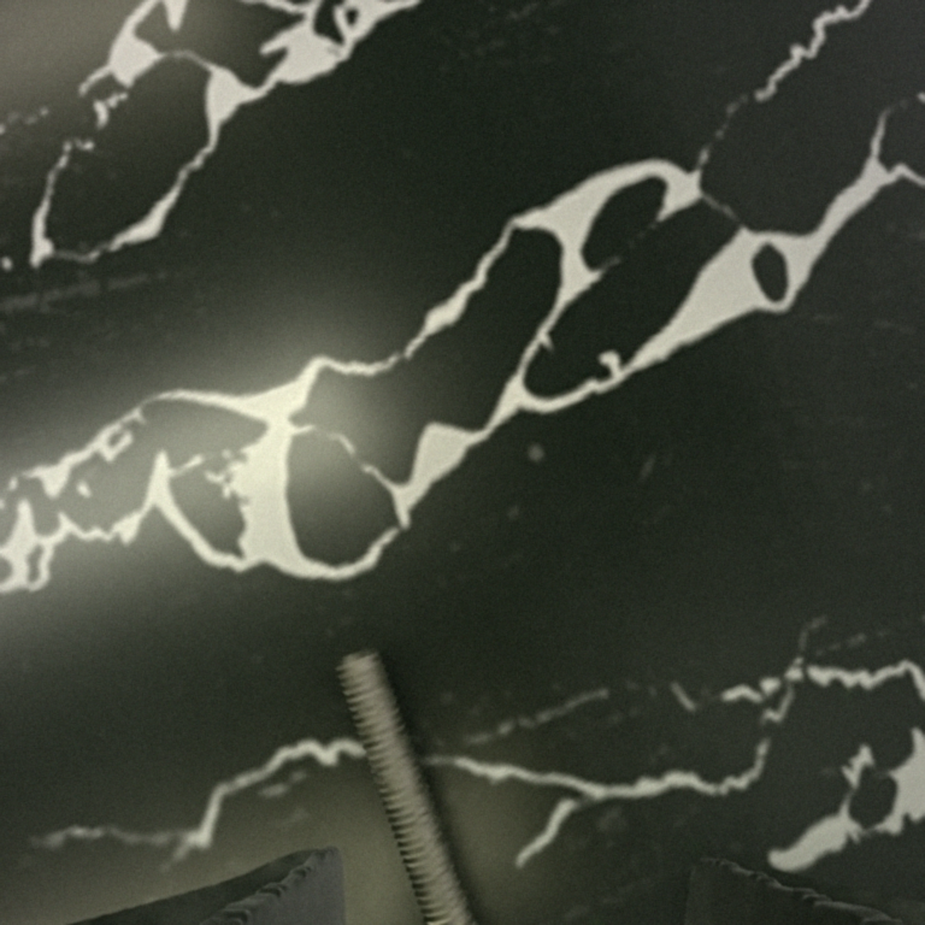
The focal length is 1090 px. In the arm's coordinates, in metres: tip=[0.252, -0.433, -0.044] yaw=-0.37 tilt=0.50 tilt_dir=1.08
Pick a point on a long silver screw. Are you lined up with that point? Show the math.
Long silver screw: pixel (390, 775)
Spot straight below the gripper: (486, 785)
Error right in the picture ≈ -0.012 m
Error up in the picture ≈ 0.003 m
Picture right, in the arm's axes = (cos(yaw), sin(yaw)) = (cos(-0.37), sin(-0.37)) = (0.932, -0.362)
Picture up, in the arm's axes = (-sin(yaw), cos(yaw)) = (0.362, 0.932)
Move = error right * picture right + error up * picture up = -0.012 * (0.932, -0.362) + 0.003 * (0.362, 0.932) = (-0.010, 0.007) m
Goal = tip + move = (0.252, -0.433) + (-0.010, 0.007) = (0.242, -0.426) m
Length of the move = sqrt((-0.010)^2 + 0.007^2) = 0.012 m
Lined up (within 0.02 m)? 0.012 < 0.02, so yes
